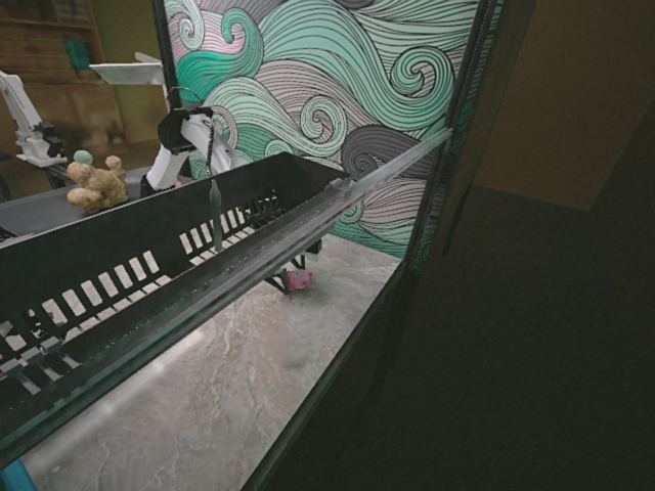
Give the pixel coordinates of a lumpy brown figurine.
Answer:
[100,180]

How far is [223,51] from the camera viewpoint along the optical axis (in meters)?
1.008

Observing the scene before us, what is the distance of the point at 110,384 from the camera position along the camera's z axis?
0.506ft

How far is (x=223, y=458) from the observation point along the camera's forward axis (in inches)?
17.92

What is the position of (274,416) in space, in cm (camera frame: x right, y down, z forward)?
(-8.7, 28.2, 51.2)

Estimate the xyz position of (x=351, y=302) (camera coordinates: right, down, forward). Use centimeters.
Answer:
(5.9, 13.9, 76.0)

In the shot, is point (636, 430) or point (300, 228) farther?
point (636, 430)

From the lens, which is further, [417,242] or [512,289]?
[512,289]

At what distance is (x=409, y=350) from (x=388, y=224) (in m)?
0.909

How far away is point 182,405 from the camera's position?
0.516 metres

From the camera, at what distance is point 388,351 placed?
1155 mm

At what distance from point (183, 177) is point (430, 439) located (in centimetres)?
148.0

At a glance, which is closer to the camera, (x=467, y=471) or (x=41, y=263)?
(x=41, y=263)

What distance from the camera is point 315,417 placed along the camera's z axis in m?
1.275

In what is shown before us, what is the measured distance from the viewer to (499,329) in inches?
70.06

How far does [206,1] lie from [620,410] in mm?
2309

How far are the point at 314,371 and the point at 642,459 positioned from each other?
1.552m

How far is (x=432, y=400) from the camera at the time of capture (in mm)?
1380
